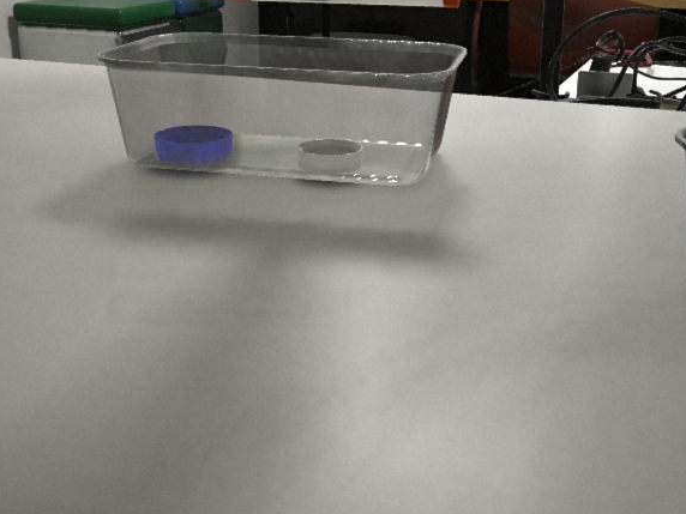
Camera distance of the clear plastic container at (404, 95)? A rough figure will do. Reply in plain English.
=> About 40 centimeters from the camera.
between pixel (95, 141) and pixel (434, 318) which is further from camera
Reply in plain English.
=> Pixel (95, 141) is more distant.
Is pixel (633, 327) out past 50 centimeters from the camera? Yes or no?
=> no
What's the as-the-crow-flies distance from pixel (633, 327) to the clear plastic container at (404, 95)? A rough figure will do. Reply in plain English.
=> It comes to 16 centimeters.
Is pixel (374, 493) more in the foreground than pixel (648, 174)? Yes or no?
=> yes
